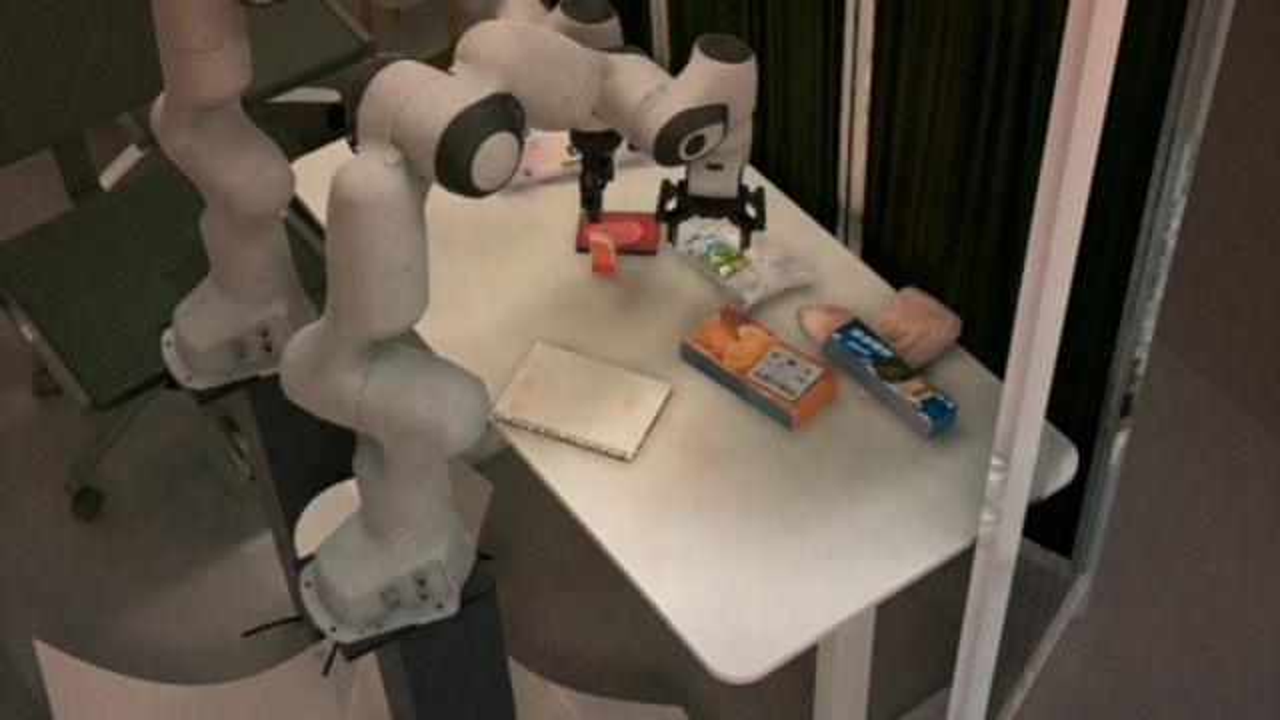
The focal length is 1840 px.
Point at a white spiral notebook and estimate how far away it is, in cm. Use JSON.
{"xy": [579, 399], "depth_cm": 252.8}
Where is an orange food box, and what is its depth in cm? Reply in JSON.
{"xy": [741, 357], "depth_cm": 253.1}
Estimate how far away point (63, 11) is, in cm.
307.3
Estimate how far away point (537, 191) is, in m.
2.84
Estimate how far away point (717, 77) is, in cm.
222.7
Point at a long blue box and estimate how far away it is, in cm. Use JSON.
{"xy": [877, 365], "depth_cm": 250.9}
